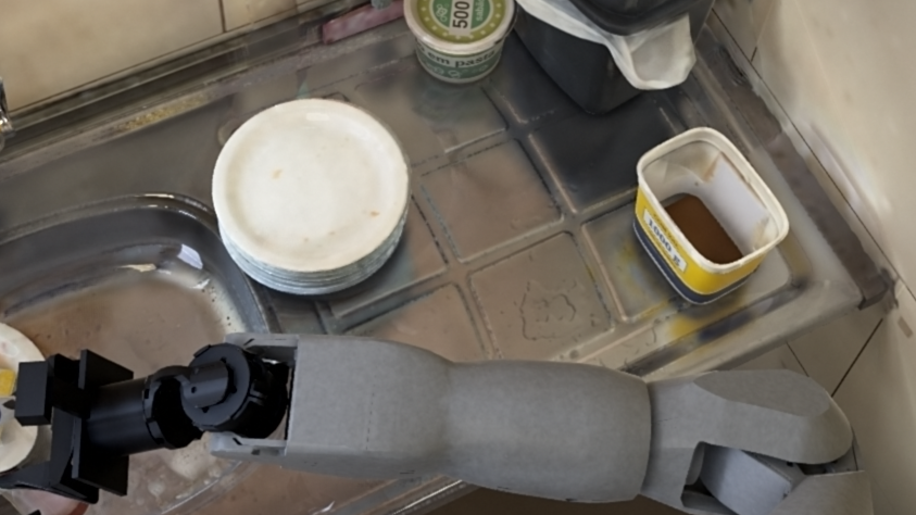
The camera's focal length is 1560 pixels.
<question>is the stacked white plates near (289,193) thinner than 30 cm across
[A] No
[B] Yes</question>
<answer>[B] Yes</answer>
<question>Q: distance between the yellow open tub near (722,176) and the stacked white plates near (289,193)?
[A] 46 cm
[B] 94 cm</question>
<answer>[A] 46 cm</answer>
